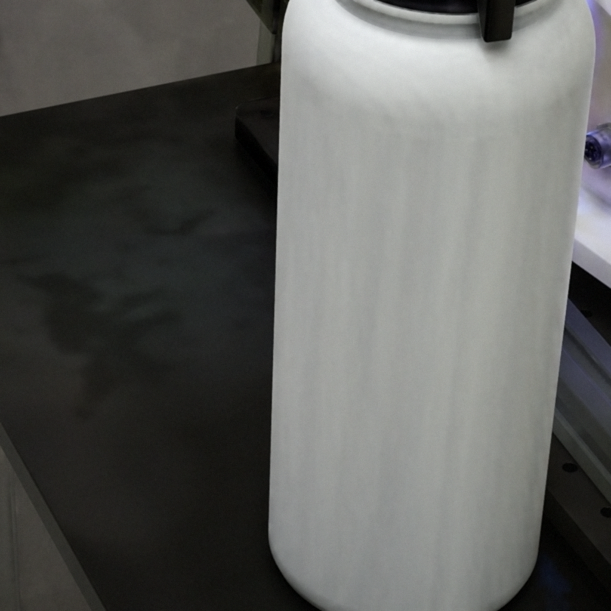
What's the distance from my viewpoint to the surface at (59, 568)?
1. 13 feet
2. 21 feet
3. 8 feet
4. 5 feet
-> 4. 5 feet
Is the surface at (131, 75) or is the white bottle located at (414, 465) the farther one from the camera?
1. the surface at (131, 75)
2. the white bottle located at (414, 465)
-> 1. the surface at (131, 75)
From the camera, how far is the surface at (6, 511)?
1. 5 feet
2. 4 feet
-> 1. 5 feet
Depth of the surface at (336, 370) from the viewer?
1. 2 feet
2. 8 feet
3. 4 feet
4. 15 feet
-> 1. 2 feet
